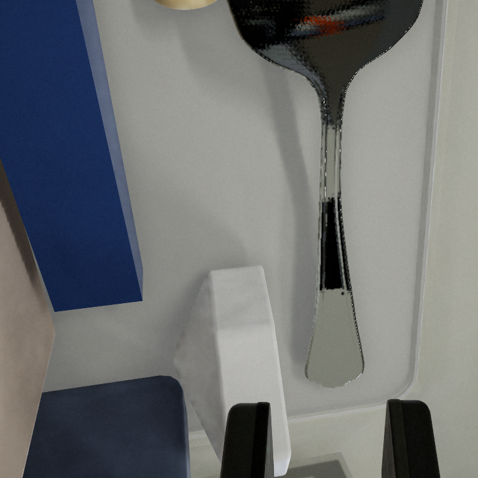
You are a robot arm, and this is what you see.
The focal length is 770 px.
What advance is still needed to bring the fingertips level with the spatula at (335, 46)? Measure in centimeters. 8.6
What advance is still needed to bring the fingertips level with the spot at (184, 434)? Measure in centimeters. 6.7
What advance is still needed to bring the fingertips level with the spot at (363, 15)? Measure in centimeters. 8.8
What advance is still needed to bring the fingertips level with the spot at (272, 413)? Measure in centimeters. 5.0
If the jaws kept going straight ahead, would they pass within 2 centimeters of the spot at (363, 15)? no
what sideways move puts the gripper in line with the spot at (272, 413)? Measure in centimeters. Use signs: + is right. -1.3
